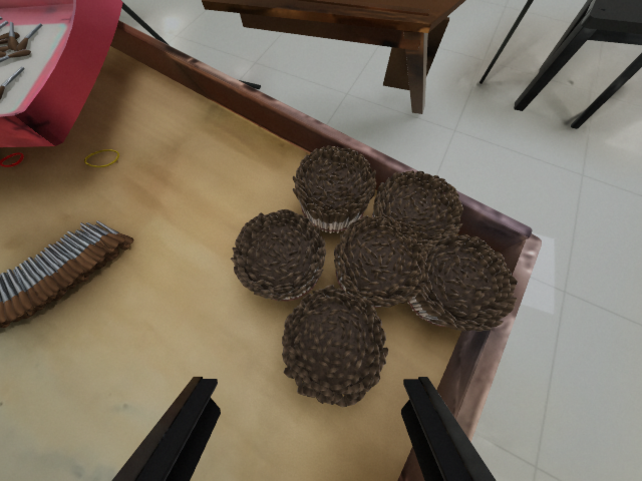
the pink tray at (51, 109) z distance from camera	213 millimetres
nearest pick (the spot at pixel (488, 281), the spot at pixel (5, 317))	The spot at pixel (488, 281)
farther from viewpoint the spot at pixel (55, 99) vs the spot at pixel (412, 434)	The spot at pixel (55, 99)
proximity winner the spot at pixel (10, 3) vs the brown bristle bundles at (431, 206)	The brown bristle bundles at (431, 206)
